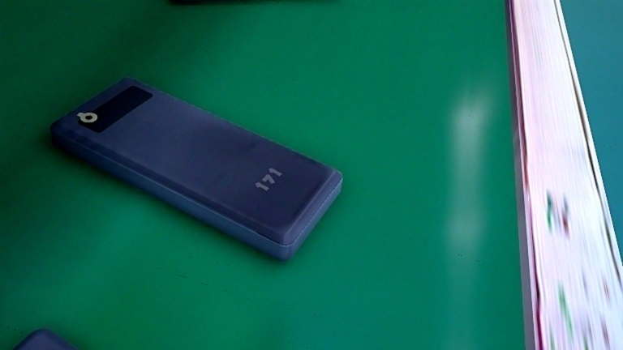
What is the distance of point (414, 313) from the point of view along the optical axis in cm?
19.5

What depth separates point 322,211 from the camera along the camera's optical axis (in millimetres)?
218

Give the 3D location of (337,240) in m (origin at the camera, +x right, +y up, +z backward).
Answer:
(0.010, -0.025, -0.215)

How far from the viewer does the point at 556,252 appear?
22.1cm

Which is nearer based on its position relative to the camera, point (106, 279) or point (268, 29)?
point (106, 279)

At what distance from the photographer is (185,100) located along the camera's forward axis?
0.267 meters

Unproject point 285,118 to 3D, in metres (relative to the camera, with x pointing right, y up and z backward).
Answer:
(-0.012, 0.027, -0.267)

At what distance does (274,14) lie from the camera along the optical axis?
0.342 m

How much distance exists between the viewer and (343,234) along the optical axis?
8.56 inches

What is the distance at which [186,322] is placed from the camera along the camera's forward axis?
0.180 metres

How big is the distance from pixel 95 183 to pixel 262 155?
0.066m

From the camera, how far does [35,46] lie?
0.927 feet

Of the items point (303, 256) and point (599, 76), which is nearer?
point (303, 256)

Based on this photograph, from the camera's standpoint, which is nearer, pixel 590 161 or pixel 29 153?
pixel 29 153

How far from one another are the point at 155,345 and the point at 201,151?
0.261 feet

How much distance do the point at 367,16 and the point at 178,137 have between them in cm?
17.8

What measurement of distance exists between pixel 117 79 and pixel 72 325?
0.444 feet

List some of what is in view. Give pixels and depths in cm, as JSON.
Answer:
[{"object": "navy blue rectangular slab", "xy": [246, 207], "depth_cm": 20.5}]
